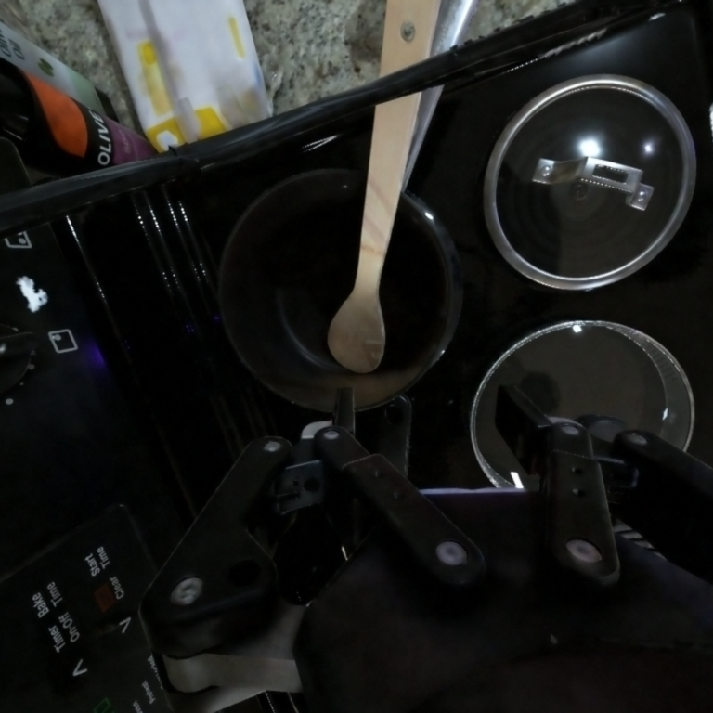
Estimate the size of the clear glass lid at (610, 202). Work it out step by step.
Physical size ~ 17.7 cm
Opposite edges: (519, 111), (660, 252)
Size in pixels = sqrt((660 - 519)**2 + (252 - 111)**2) = 199 px
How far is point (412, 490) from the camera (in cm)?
8.5
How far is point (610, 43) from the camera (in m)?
0.320
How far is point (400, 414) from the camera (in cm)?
41.1
